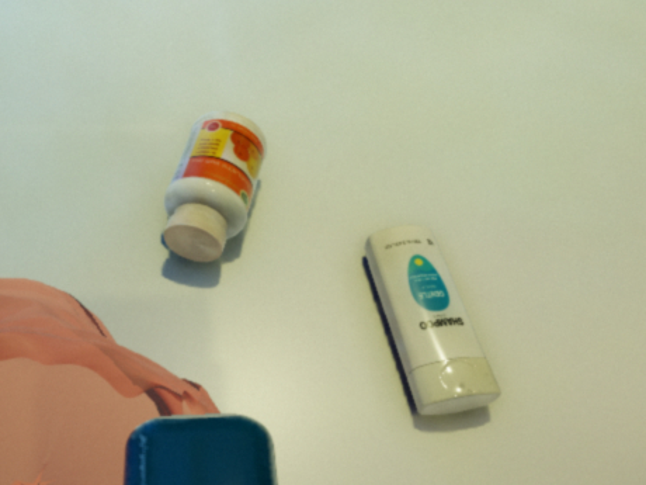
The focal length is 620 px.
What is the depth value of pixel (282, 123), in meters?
0.501
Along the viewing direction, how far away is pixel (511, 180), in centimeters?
50.2
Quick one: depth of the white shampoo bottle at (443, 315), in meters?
0.387
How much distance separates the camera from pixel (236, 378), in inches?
14.5
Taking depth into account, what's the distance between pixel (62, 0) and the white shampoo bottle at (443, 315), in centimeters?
44.4
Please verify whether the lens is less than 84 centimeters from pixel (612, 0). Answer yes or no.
yes
